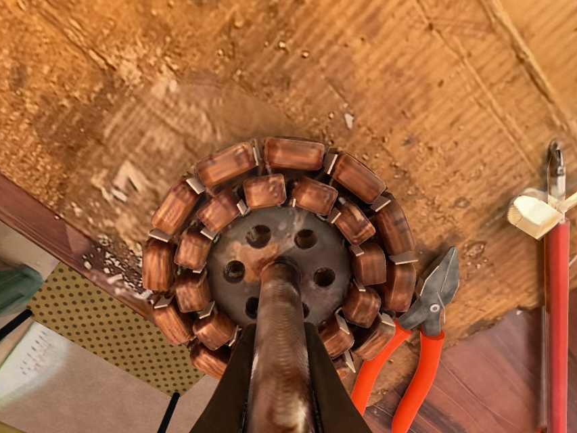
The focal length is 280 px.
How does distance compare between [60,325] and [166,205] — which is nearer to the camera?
[166,205]

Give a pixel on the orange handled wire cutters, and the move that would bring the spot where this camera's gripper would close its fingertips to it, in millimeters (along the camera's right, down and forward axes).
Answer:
[437, 283], offset (99, 3, 84)

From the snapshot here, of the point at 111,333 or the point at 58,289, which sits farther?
the point at 111,333

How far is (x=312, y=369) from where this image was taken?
71mm

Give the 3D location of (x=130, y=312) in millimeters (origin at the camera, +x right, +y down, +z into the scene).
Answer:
(-411, 250, 710)

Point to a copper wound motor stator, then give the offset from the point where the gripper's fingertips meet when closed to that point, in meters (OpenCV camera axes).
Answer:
(203, 275), offset (-0.037, -0.013, 0.034)

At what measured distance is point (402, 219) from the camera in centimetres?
12.0

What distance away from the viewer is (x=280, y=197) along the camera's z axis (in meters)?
0.115

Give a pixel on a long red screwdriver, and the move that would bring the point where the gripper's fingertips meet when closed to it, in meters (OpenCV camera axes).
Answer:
(557, 373), offset (0.203, 0.076, 0.113)

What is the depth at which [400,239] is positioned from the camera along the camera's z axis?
0.123 m

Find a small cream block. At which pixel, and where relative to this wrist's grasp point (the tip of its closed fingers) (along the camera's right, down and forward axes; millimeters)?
(533, 209), offset (146, -45, 68)

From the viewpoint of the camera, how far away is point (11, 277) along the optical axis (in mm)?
999

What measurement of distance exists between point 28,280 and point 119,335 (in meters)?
0.611

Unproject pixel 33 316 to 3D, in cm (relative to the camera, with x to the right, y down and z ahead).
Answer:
(-65.8, 25.9, 70.4)

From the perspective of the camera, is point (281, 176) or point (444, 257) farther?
point (444, 257)

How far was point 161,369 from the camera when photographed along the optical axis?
2.541 feet

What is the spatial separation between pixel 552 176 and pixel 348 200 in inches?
5.45

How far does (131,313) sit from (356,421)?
0.806 m

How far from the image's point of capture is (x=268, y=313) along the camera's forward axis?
8.9 centimetres

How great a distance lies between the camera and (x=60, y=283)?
2.216ft
